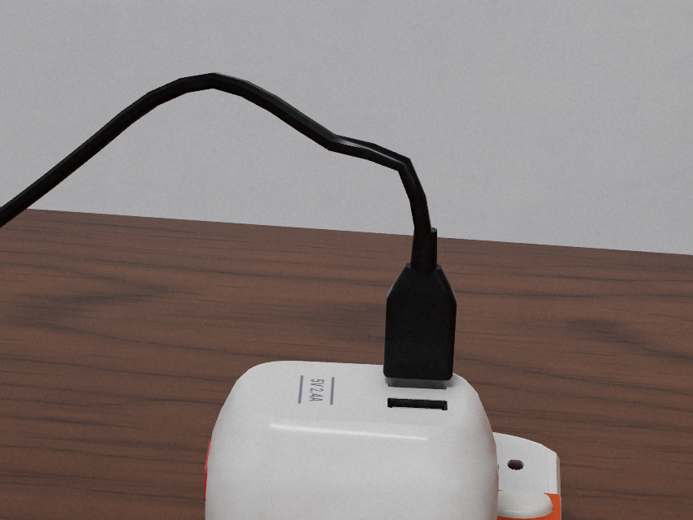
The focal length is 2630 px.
1. what is distance of the usb plug at <408, 326> to the camera
Answer in cm. Leave out the unit.
58.1
2. i need the depth for the surface at <465, 471>
Answer in cm. Leave out the unit.
56.8
3. Need depth of the surface at <458, 100> from the camera. Answer in cm. Leave out the unit.
86.5
4. Can you tell if the surface at <182, 15> is more than 100 cm away from the camera? Answer yes or no.
No
